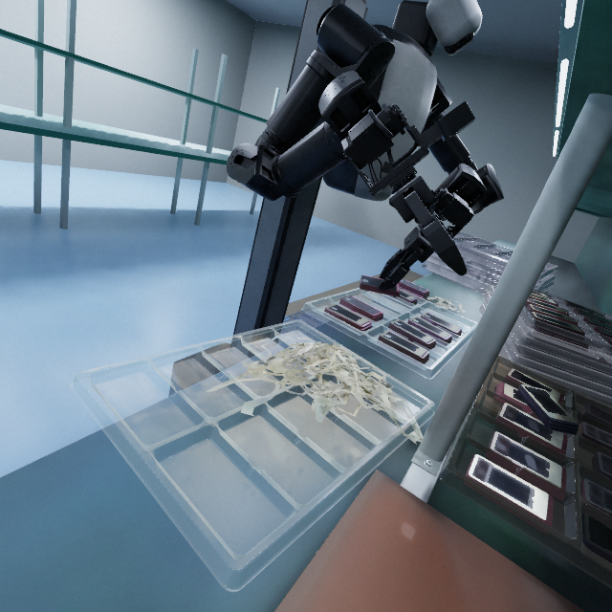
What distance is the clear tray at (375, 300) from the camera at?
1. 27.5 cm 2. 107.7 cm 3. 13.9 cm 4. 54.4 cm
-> 2. 107.7 cm
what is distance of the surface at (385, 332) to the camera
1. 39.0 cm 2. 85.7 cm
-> 2. 85.7 cm
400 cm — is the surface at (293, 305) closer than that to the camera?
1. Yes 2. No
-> 1. Yes
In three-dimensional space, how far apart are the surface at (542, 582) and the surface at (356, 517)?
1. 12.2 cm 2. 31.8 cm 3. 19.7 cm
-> 3. 19.7 cm
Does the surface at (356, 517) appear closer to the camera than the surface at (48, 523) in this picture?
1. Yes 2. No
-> 2. No
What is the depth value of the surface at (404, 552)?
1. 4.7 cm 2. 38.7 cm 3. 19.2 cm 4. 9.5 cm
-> 2. 38.7 cm
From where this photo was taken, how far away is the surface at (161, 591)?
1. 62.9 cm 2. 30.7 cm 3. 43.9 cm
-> 2. 30.7 cm
